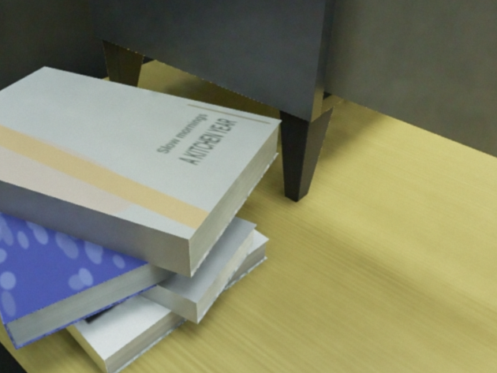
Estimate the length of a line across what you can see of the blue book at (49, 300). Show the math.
True size: about 6.6 cm
Opposite edges: (36, 340), (71, 235)
Size in pixels = sqrt((71 - 36)^2 + (340 - 235)^2) = 111 px
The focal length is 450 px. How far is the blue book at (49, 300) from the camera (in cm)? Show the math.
Distance = focal length * true size / size in pixels = 450 * 6.6 / 111 = 26.8 cm
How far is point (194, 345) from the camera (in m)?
0.309
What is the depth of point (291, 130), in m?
0.390
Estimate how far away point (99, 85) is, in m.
0.397
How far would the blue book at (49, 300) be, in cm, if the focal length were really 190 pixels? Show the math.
Distance = focal length * true size / size in pixels = 190 * 6.6 / 111 = 11.3 cm
